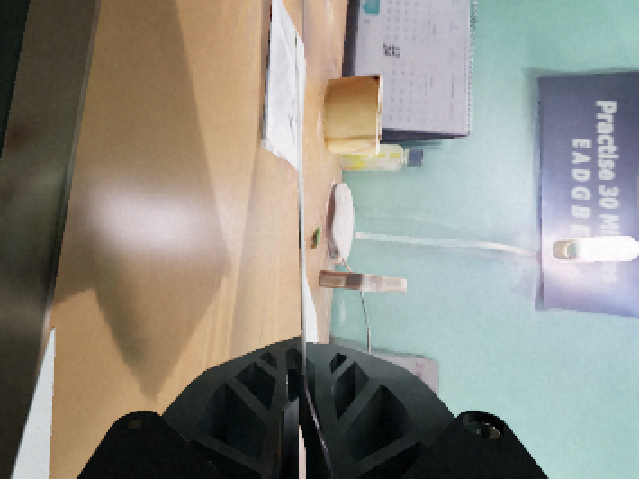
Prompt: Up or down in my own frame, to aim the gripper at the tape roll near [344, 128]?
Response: up

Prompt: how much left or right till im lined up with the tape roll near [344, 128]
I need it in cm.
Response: 6.0 cm right

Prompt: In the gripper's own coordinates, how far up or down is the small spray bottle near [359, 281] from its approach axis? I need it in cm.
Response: 10.9 cm down

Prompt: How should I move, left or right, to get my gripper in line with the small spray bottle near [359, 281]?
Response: right

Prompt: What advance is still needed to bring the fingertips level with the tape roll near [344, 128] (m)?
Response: 0.406 m

